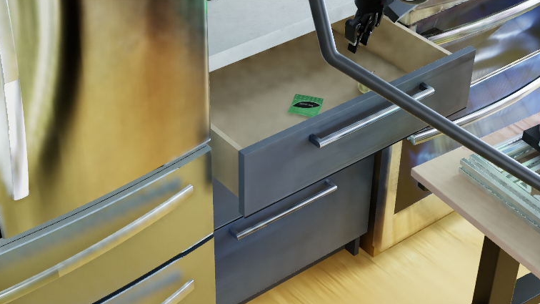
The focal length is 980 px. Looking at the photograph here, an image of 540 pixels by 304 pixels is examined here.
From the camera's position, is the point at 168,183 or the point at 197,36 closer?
the point at 197,36

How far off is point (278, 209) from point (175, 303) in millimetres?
604

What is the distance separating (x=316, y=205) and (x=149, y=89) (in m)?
1.02

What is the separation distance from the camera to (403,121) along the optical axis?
2182mm

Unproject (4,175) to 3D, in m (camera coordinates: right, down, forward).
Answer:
(-0.431, 0.038, 1.591)

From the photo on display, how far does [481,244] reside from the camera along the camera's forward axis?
2972mm

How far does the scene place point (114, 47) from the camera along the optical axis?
5.288 ft

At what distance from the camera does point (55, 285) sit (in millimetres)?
1786

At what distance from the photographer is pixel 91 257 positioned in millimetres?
1746

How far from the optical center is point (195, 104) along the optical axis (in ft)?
5.97

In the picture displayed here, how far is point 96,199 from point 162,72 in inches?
10.61

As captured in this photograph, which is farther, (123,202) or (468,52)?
(468,52)

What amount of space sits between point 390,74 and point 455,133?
845 millimetres

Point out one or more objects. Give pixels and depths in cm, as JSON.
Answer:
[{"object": "mint tea sachet", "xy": [304, 104], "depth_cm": 227.1}]

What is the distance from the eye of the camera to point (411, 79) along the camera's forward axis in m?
2.12

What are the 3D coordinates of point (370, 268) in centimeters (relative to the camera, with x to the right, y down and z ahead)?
(29.5, 34.3, 288.1)

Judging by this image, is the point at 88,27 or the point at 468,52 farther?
the point at 468,52

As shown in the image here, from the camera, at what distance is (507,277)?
7.961ft
